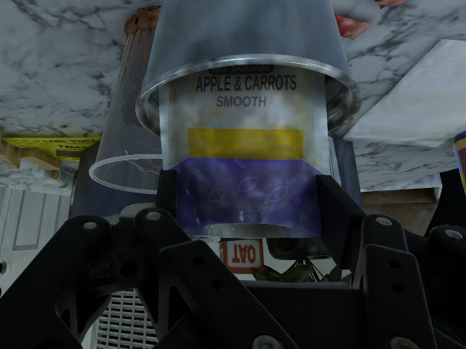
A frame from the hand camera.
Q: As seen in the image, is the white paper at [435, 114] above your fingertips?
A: yes
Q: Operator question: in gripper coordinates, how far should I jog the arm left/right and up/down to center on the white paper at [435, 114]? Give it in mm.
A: 273 mm to the right, 45 mm down
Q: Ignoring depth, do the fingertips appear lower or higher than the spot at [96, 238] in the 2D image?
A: higher
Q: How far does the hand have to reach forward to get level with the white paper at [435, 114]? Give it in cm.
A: 27.6 cm
